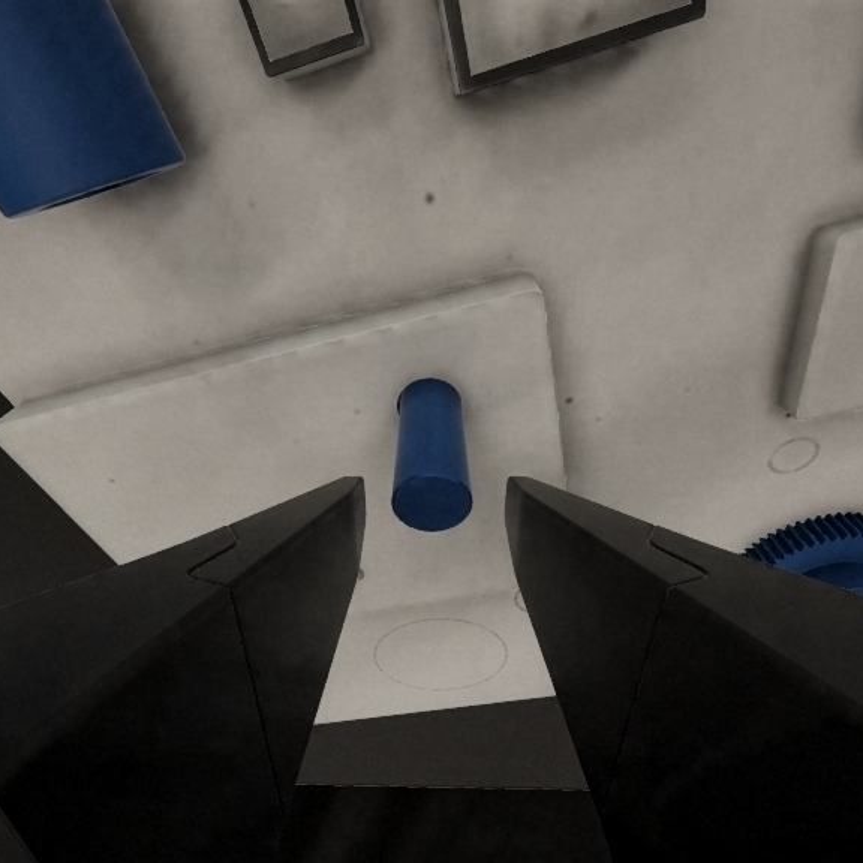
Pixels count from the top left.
> which direction should the robot hand go, and how much, to face the spot at x=162, y=406 straight on
In cm, please. Reply in plain English.
Just 7 centimetres to the left and 1 centimetre up.
> Fingertips to the blue peg: how far, in cm? Reply in plain English.
Looks like 2 centimetres.
> How far should the end effector advance along its axis to be level with the spot at x=576, y=429, in cm? Reply in plain English.
Around 5 centimetres forward.
> Is the spot at x=576, y=429 leftward or rightward of the gripper? Reply in plain English.
The answer is right.
> how far do the fingers have to go forward to get to the spot at x=162, y=406
In cm, please. Reply in plain English.
3 centimetres more.
